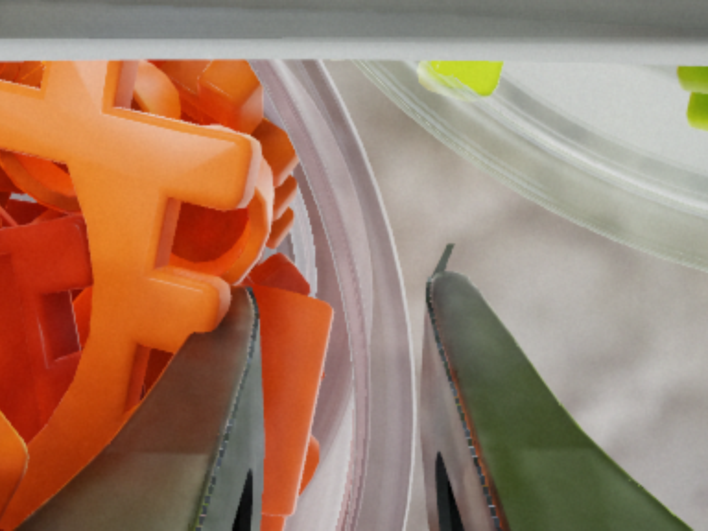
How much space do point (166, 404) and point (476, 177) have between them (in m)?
0.114

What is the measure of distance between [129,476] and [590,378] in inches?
5.11

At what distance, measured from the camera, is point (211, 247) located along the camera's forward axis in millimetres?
123

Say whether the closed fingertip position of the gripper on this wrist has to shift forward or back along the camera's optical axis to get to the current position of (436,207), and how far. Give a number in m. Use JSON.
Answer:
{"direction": "forward", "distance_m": 0.077}

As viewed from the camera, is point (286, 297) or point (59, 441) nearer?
point (59, 441)

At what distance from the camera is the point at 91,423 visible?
0.336 feet

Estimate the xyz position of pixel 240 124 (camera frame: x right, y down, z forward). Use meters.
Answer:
(-0.015, -0.019, 0.148)

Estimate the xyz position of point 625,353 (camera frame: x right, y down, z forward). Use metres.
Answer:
(0.047, 0.015, 0.191)

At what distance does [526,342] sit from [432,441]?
93 millimetres

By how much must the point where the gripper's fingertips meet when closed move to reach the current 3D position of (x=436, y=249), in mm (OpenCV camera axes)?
(16, -9, 78)

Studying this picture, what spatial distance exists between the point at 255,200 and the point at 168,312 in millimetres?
18

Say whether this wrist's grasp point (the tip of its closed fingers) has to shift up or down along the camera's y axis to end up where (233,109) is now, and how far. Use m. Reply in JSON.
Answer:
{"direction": "up", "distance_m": 0.026}

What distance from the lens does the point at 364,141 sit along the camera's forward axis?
19.4cm

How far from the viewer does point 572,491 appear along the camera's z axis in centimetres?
7.3

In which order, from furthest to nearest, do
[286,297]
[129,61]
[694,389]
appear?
1. [694,389]
2. [286,297]
3. [129,61]

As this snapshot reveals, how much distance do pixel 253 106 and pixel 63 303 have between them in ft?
0.152

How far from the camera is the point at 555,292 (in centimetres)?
19.1

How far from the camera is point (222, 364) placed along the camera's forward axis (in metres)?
0.094

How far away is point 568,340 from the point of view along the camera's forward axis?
0.192m

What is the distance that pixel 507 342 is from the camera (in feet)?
0.312

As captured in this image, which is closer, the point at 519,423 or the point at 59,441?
the point at 519,423

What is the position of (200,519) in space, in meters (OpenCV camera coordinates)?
(-0.010, 0.017, 0.072)

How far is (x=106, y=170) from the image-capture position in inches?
3.94

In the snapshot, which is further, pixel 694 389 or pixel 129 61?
pixel 694 389

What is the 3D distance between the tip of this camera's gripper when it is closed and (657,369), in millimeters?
92

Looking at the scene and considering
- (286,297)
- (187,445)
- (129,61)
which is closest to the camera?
(187,445)
